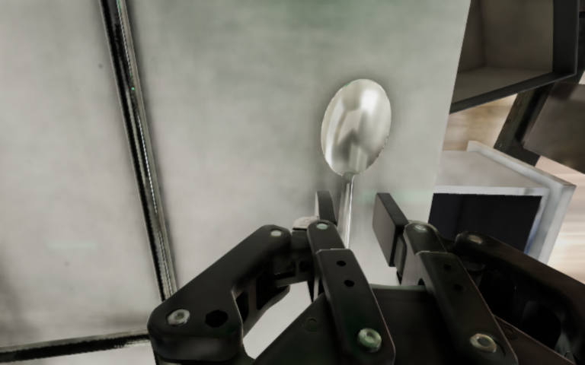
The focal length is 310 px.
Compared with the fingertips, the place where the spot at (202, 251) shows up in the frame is lower.
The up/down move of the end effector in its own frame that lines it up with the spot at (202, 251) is 3.5 cm down.
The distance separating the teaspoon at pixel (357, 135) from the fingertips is 3.9 cm.
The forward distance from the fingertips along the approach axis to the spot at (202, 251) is 0.8 cm.
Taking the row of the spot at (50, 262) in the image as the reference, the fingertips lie above it.
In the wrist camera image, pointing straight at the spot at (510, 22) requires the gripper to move up.
